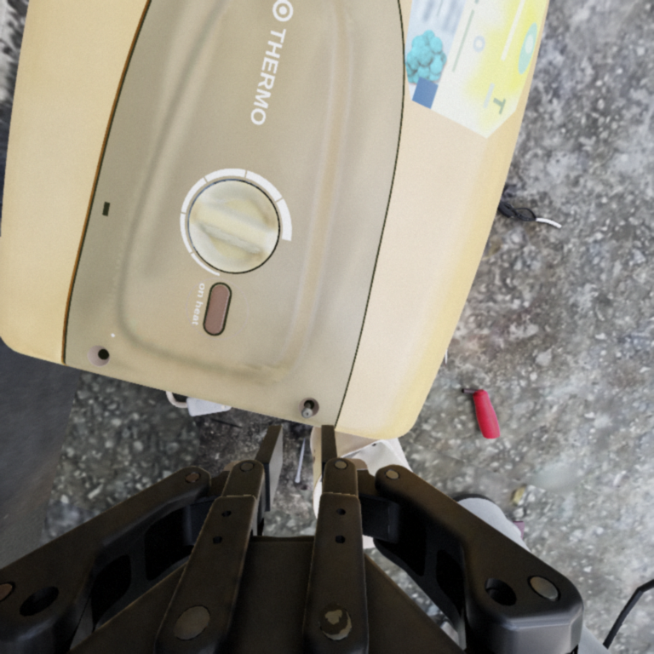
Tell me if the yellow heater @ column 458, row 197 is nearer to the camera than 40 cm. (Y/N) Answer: Y
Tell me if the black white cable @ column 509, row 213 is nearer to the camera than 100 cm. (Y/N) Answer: Y
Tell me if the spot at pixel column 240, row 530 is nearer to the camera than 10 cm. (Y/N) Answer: Y
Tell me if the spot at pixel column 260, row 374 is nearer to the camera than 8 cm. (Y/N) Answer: N
